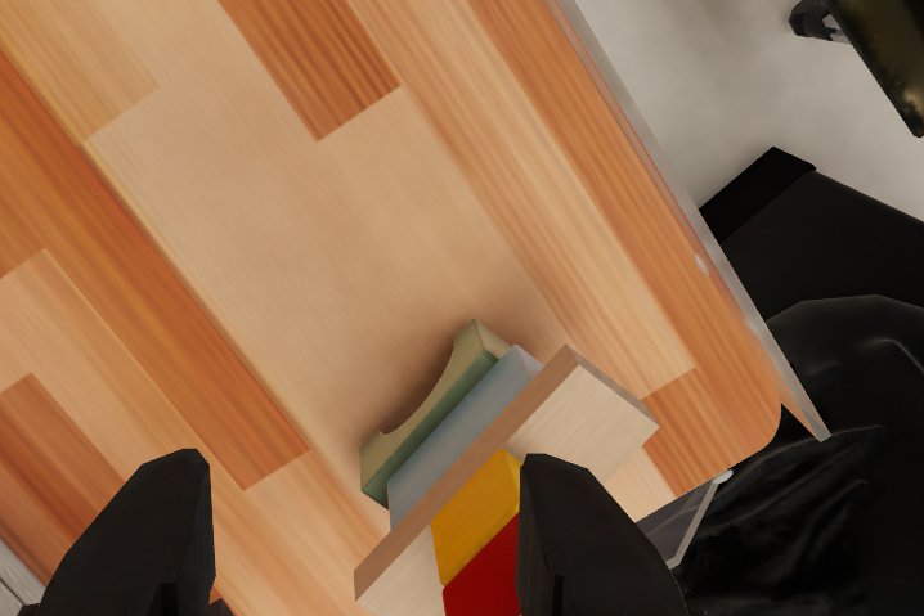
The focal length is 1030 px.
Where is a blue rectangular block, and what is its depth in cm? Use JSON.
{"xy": [497, 396], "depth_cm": 28.9}
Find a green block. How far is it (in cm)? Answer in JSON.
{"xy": [478, 341], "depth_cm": 31.5}
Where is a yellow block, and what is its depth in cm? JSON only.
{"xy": [493, 502], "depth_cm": 25.0}
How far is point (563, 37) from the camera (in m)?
0.307
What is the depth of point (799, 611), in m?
0.446
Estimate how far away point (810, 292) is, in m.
0.673
